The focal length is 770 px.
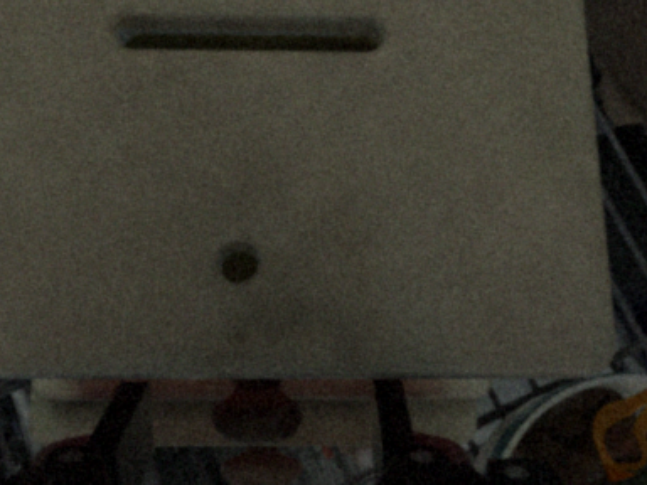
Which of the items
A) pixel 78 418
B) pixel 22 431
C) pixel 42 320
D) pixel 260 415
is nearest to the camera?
pixel 42 320

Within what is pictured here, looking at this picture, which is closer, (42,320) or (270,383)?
(42,320)

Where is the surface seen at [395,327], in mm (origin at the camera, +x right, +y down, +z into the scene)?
(14, 17, 156)

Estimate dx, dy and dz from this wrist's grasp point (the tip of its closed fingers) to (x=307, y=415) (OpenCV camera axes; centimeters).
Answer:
(1.1, 1.3, 4.6)

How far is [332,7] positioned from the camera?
172mm

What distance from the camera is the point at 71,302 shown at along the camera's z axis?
154 mm

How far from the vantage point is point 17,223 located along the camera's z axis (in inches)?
6.21

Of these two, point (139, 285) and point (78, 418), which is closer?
point (139, 285)

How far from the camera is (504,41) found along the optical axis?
17.2 centimetres

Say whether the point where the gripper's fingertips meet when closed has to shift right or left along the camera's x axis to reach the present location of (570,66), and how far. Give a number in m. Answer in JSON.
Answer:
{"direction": "right", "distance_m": 0.071}

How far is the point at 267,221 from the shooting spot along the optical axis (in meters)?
0.160

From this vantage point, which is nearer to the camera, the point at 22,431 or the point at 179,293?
the point at 179,293

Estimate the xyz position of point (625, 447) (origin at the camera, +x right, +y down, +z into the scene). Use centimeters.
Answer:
(13.6, 9.2, 34.8)

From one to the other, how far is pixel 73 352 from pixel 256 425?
2.25 inches

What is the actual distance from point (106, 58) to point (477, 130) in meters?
0.082

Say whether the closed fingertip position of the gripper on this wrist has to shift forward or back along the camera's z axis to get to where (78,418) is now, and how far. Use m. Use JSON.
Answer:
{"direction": "forward", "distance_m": 0.043}

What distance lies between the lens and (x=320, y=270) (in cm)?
15.8

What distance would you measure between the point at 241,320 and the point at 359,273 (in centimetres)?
2.6

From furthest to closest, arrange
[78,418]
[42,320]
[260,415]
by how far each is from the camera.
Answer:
[78,418]
[260,415]
[42,320]

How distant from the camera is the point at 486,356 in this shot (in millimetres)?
155

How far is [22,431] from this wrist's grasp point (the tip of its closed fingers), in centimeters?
68.5

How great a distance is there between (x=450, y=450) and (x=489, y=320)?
3.7cm

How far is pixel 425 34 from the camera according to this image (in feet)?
0.563

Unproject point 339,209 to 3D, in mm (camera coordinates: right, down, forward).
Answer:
(3, -7, 161)

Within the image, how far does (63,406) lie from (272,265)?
0.134m

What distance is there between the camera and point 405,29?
17.2 cm

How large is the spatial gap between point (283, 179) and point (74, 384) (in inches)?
4.98
